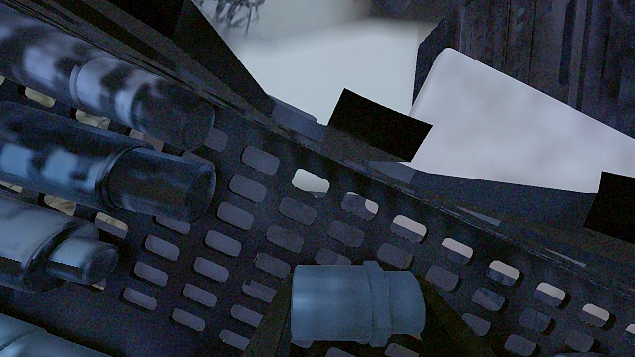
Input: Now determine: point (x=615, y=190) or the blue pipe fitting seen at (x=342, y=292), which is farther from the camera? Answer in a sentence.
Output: The blue pipe fitting seen at (x=342, y=292), it's more distant.
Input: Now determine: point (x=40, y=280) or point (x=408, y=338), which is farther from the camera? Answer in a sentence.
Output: Point (x=408, y=338), it's more distant.
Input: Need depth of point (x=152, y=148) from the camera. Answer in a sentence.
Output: The camera is 4.3 in from point (x=152, y=148).
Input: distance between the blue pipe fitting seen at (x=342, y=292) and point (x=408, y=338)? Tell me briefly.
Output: Somewhere around 2.5 in.
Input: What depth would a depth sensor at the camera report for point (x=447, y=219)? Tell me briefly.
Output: Approximately 4.8 in.
